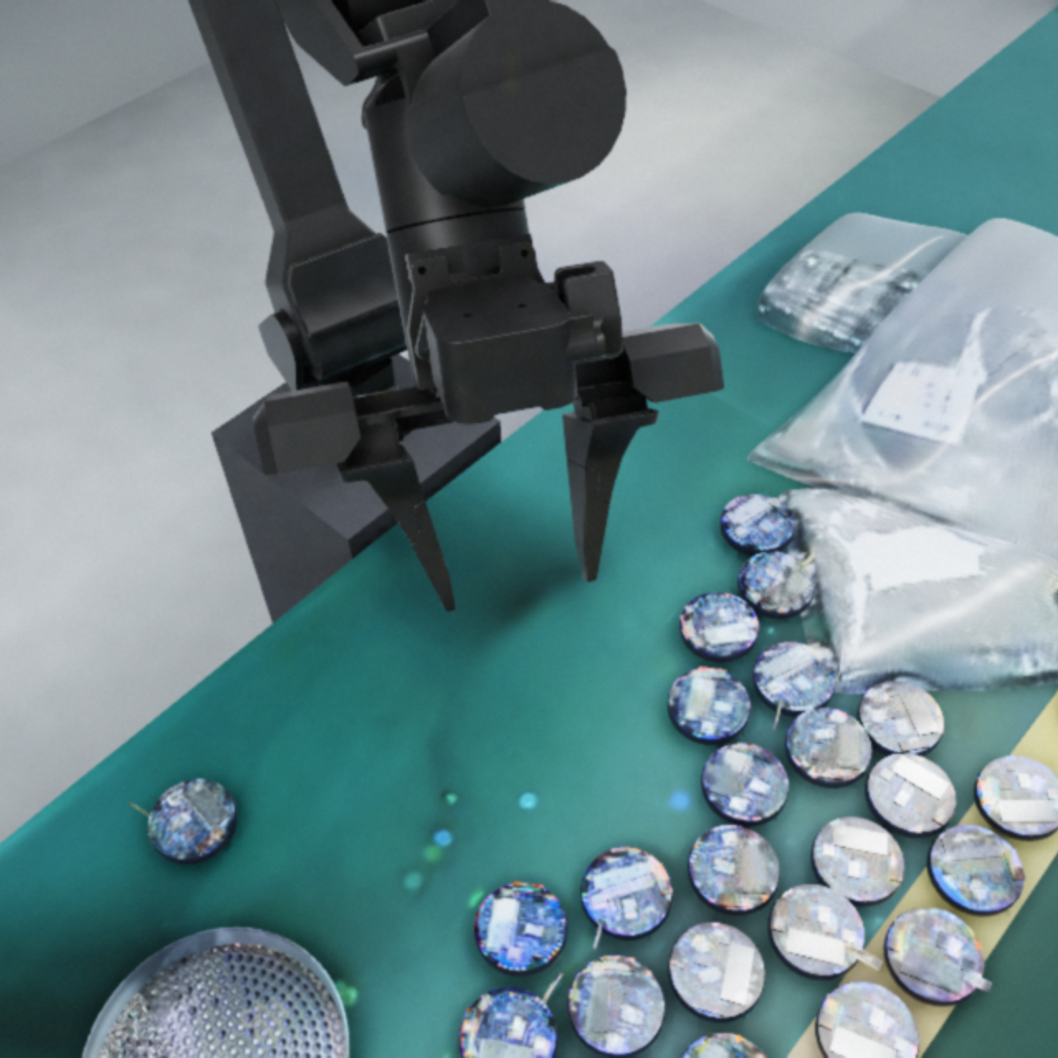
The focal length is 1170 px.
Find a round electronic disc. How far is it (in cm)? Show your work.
Location: (184, 834)
Edge pixels: (148, 838), (236, 805)
Size in the image = sqrt((236 - 148)^2 + (838 - 805)^2) = 94 px
Real size ≈ 4.6 cm
Distance from the camera = focal length * real size / size in the image = 1170 * 4.6 / 94 = 57.3 cm
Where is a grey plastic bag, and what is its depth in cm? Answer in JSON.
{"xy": [876, 619], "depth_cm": 67.0}
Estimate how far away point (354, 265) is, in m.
0.663
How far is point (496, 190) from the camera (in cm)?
39.5
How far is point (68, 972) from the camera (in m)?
0.568
